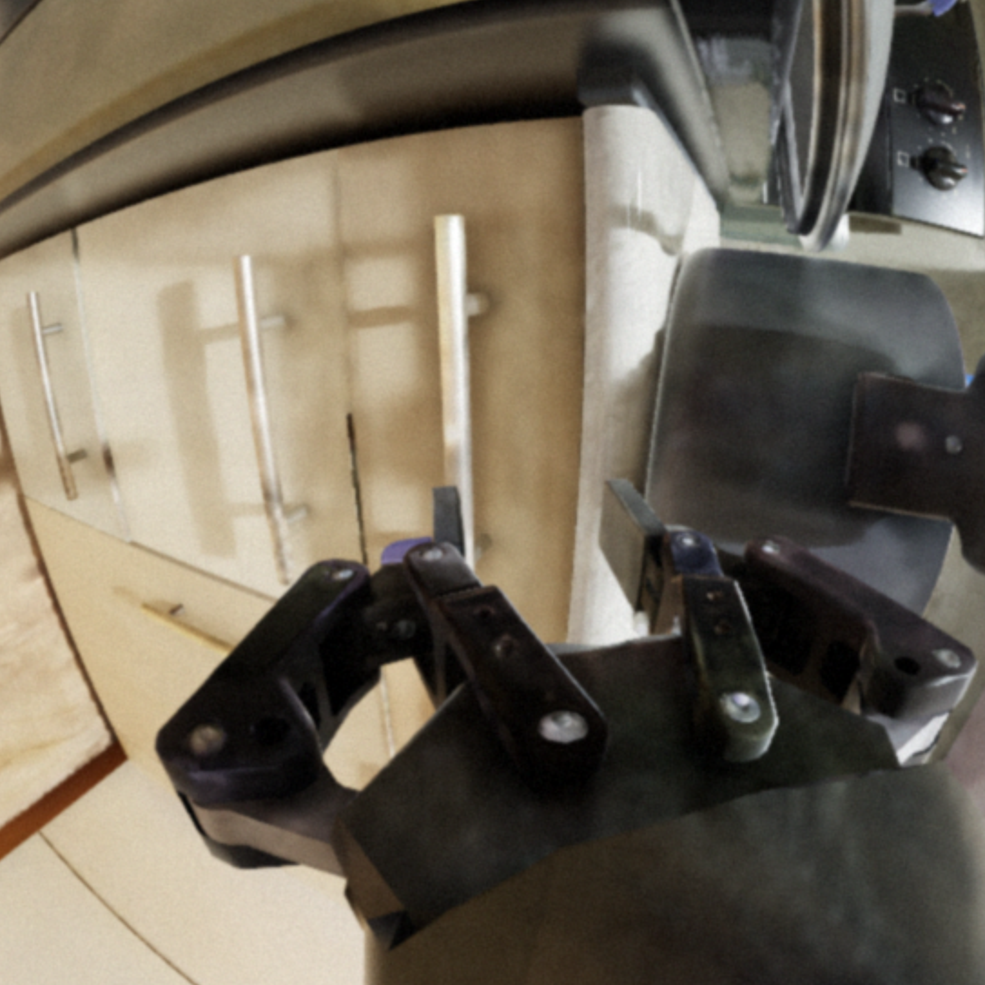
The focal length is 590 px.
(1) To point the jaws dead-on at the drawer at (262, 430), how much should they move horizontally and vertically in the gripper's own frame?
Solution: 12.1 cm left and 2.2 cm down.
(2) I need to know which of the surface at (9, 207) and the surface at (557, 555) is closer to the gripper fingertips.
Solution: The surface at (557, 555).
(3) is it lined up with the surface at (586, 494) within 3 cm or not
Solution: No.
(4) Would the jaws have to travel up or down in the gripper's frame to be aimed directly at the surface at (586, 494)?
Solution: Down.
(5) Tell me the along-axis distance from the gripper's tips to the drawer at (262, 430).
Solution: 15.9 cm.
